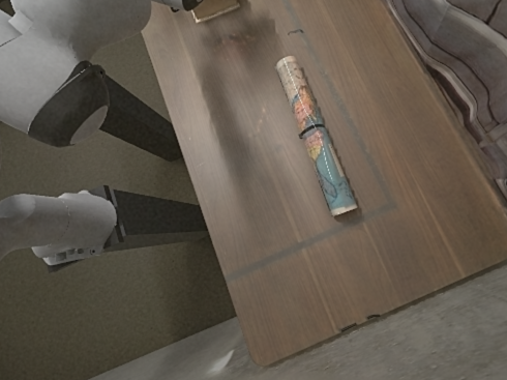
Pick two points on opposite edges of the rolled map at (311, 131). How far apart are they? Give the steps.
True size ~ 45.2 cm
Opposite edges: (282, 58), (344, 212)
Apparent size = sqrt((344 - 282)**2 + (212 - 58)**2) = 166 px
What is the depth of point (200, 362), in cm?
98.3
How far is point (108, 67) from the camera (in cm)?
191.9
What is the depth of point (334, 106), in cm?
82.3
